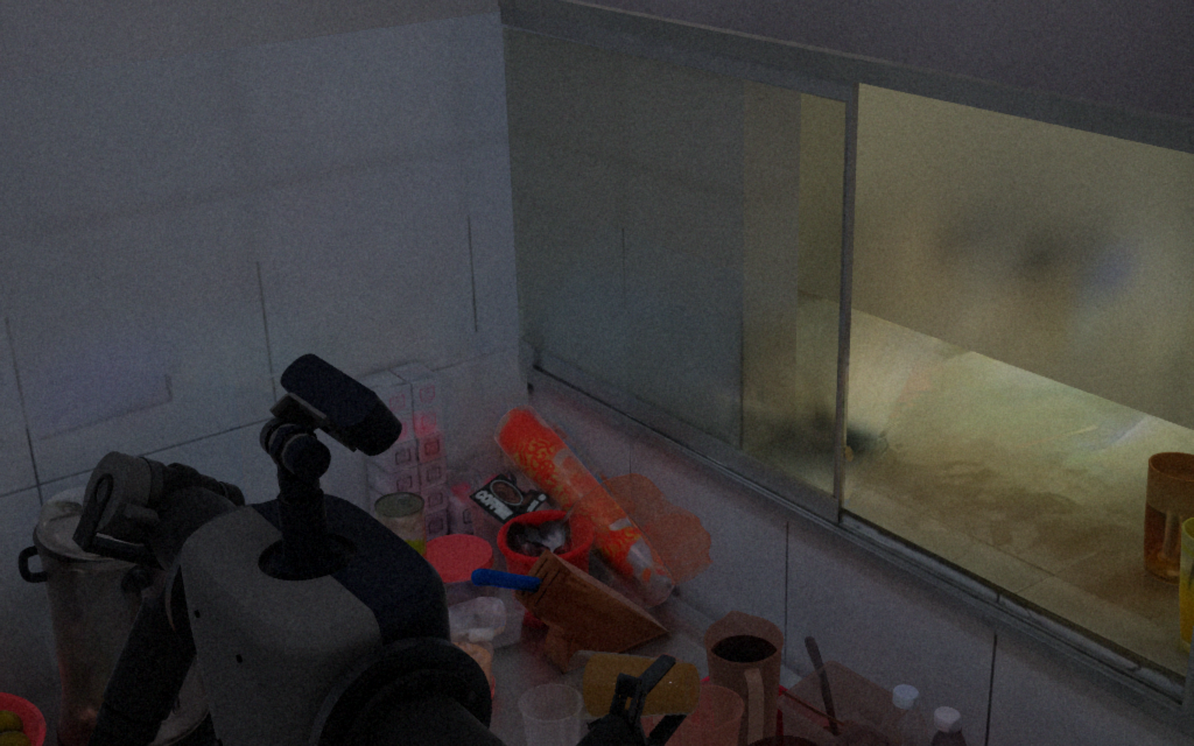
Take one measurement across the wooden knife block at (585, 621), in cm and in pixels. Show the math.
Actual size ≈ 15.4 cm
Opposite edges: (554, 666), (610, 588)
Apparent size = √((610 − 554)² + (666 − 588)²) = 96 px
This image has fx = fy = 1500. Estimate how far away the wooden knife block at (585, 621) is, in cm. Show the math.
Distance from the camera = focal length × actual size / apparent size = 1500 × 15.4 / 96 = 240.6 cm
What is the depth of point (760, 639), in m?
2.194
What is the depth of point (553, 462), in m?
2.665
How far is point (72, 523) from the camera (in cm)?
208.1
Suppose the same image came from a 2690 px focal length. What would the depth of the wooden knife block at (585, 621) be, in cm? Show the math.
Distance from the camera = focal length × actual size / apparent size = 2690 × 15.4 / 96 = 431.5 cm
